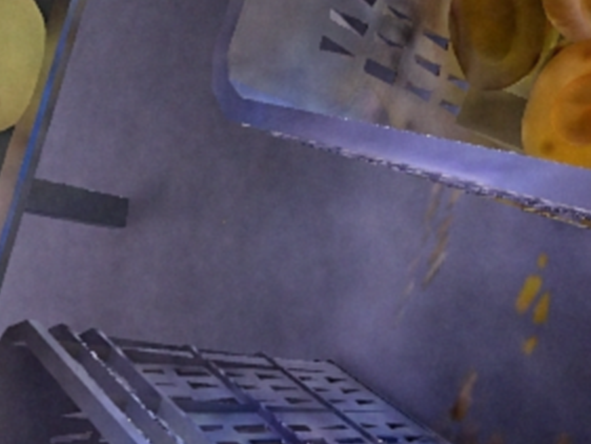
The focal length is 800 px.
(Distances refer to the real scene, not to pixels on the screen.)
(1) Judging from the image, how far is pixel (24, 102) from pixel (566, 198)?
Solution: About 17.2 cm.
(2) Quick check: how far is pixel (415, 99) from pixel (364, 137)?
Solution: About 18.3 cm.
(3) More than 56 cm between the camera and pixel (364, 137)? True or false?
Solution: False.
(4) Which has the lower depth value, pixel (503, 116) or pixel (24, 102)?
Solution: Pixel (24, 102).
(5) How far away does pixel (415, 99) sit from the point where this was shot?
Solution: About 48.8 cm.
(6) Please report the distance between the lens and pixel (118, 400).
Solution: About 43.7 cm.
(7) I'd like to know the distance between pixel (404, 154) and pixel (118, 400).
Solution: About 22.7 cm.
